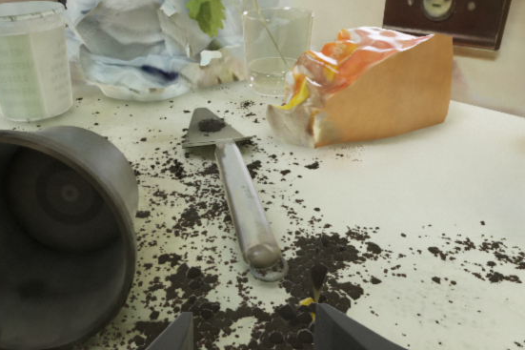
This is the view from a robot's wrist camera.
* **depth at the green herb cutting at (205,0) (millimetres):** 432
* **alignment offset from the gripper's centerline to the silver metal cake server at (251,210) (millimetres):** 10 to the right, 26 down
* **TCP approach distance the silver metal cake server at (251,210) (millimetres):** 143
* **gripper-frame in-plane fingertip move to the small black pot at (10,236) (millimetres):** 127 to the left, 32 down
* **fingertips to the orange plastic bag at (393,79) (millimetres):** 276
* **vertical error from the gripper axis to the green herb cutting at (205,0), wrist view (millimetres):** 110 up
